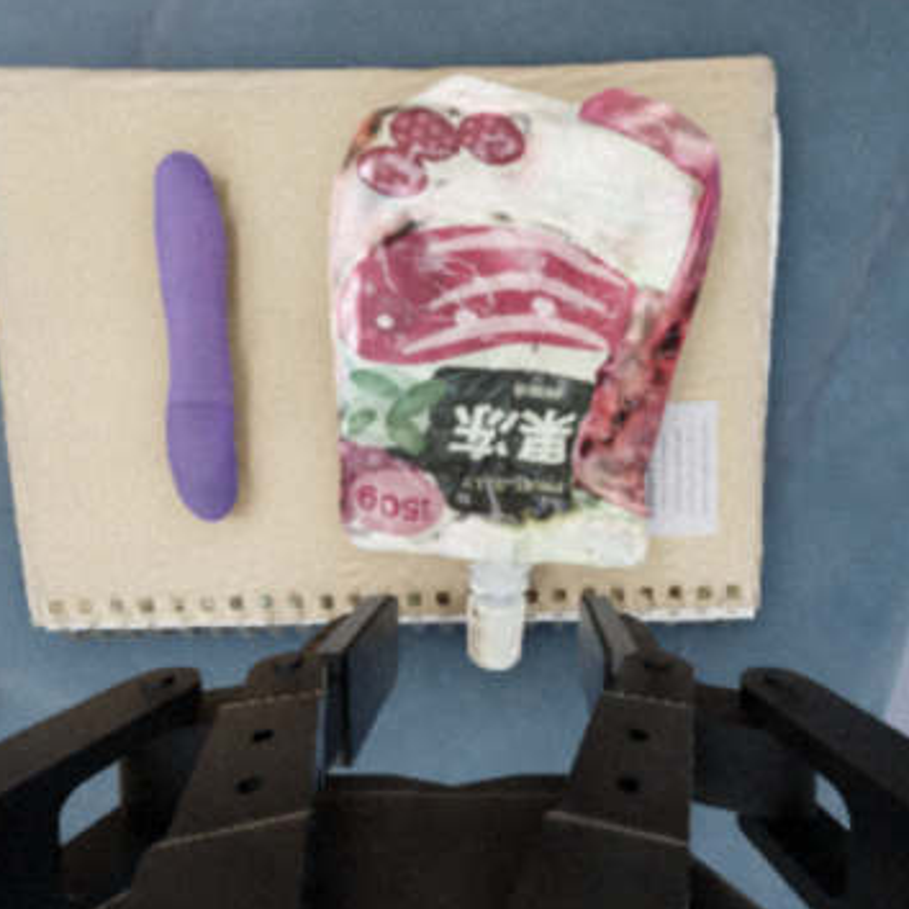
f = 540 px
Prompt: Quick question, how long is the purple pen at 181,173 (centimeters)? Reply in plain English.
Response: Taking its longest dimension, the purple pen at 181,173 measures about 6.1 centimetres.

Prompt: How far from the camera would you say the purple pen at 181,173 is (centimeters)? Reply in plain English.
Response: The range from the camera to the purple pen at 181,173 is 13.0 centimetres.

